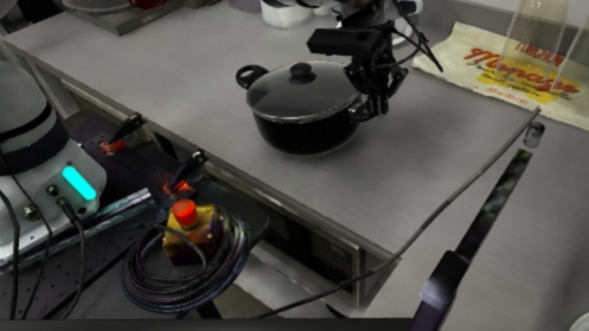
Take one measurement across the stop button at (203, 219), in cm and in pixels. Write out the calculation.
Real size ≈ 6.7 cm
Opposite edges: (187, 238), (215, 207)
Size in the image = √((215 - 187)² + (238 - 207)²) = 42 px
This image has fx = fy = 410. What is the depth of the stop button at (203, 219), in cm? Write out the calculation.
Distance from the camera = focal length × real size / size in the image = 410 × 6.7 / 42 = 65.4 cm
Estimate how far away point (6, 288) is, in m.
0.644
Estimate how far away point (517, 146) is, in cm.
89.8
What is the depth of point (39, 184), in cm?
62.5
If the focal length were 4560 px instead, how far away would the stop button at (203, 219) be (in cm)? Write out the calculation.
Distance from the camera = focal length × real size / size in the image = 4560 × 6.7 / 42 = 727.4 cm
